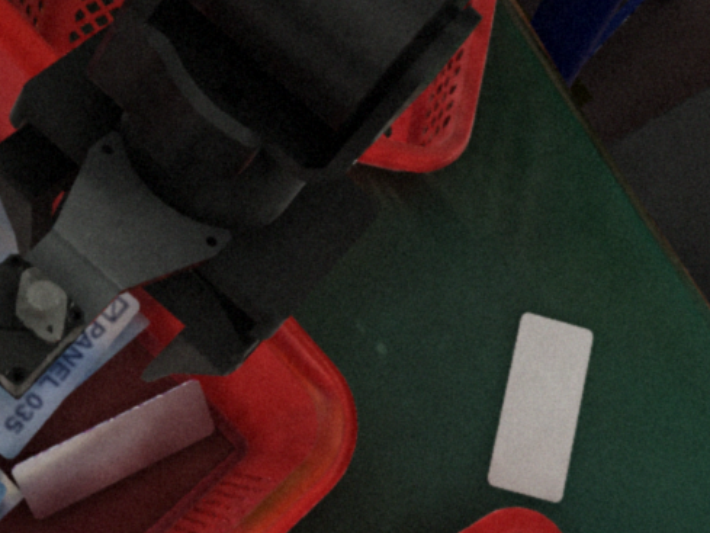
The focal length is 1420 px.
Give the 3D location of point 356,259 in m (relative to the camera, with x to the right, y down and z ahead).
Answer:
(0.001, -0.003, 0.665)

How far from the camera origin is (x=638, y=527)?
65.7 cm

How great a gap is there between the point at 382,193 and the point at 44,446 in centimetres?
19.3

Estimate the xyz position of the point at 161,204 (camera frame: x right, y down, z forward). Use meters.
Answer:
(-0.055, -0.018, 0.407)

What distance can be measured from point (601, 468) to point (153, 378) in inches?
10.17

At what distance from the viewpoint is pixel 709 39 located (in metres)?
1.556

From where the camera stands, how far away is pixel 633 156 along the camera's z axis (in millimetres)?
1244

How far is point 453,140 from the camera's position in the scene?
2.030 feet

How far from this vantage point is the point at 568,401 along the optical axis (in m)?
0.663

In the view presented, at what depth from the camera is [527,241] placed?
2.233 ft

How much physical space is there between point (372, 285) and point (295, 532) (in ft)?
0.386

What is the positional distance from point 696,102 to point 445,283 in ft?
2.205

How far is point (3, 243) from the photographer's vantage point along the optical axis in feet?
1.985

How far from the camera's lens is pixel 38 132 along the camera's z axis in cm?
44.0

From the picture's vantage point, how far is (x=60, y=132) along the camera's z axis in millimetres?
407

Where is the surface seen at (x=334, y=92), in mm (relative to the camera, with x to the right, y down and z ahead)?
(-5, -44, 354)
